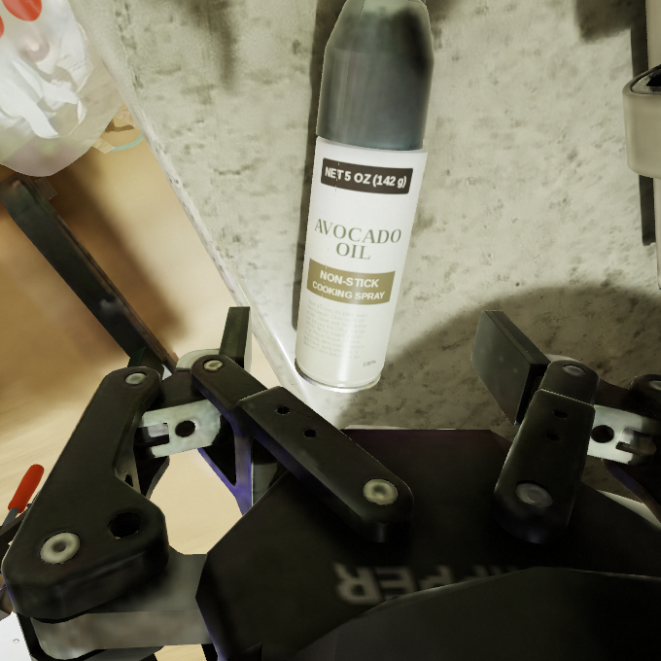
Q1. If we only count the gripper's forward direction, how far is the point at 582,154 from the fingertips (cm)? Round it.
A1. 11

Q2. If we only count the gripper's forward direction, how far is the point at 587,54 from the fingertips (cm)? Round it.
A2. 11

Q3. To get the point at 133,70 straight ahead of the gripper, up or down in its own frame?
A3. up

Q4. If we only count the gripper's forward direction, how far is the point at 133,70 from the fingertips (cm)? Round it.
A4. 9

